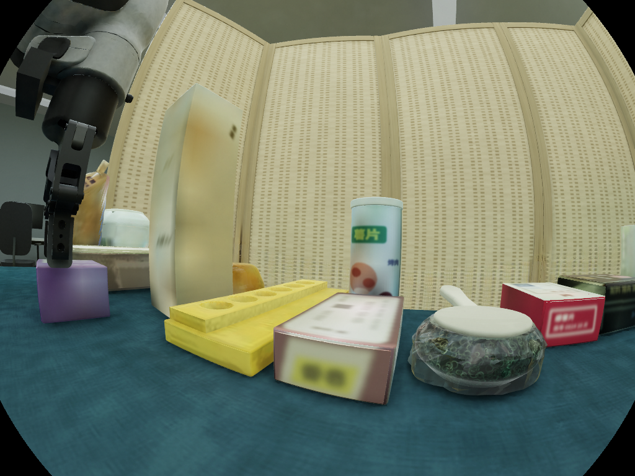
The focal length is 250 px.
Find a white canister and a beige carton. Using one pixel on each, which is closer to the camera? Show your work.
White canister: pixel (382, 255), depth ≈ 23.1 cm
Beige carton: pixel (200, 219), depth ≈ 20.0 cm
Depths: 20.0 < 23.1
Closer: beige carton
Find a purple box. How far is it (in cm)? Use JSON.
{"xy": [55, 286], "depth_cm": 10.9}
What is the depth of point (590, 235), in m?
0.402
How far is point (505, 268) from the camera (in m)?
0.568
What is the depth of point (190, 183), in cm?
18.7
